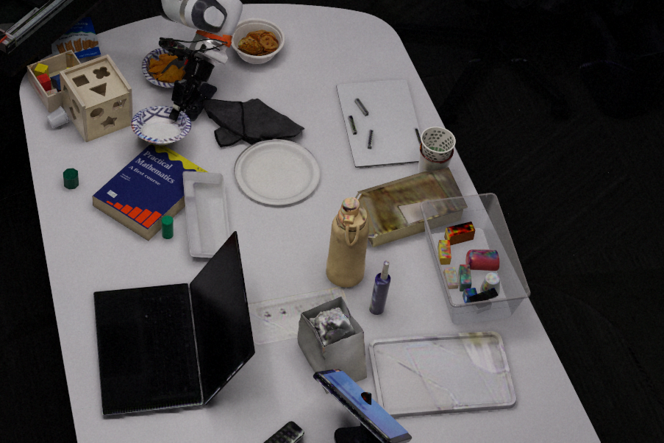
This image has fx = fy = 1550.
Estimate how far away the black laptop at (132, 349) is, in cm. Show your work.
Real size ≈ 22.8 cm
Edge pixels: (97, 353), (195, 344)
Size in the image = √((195 − 97)² + (353 − 344)²) = 98 px
Depth = focal length × real size / size in the image = 1550 × 22.8 / 98 = 360.6 cm
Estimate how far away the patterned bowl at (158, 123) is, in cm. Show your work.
Real size ≈ 15.0 cm
Edge pixels: (131, 125), (191, 125)
Size in the image = 191 − 131 = 60 px
Depth = focal length × real size / size in the image = 1550 × 15.0 / 60 = 387.5 cm
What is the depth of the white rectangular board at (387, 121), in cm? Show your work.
Real size ≈ 19.6 cm
Edge pixels: (345, 126), (416, 119)
Size in the image = √((416 − 345)² + (126 − 119)²) = 71 px
Depth = focal length × real size / size in the image = 1550 × 19.6 / 71 = 427.9 cm
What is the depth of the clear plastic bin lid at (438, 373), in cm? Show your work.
Real size ≈ 33.0 cm
Edge pixels: (372, 379), (509, 368)
Size in the image = √((509 − 372)² + (379 − 368)²) = 137 px
Depth = focal length × real size / size in the image = 1550 × 33.0 / 137 = 373.4 cm
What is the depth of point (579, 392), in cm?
461.2
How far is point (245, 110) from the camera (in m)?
4.136
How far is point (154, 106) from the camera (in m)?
4.042
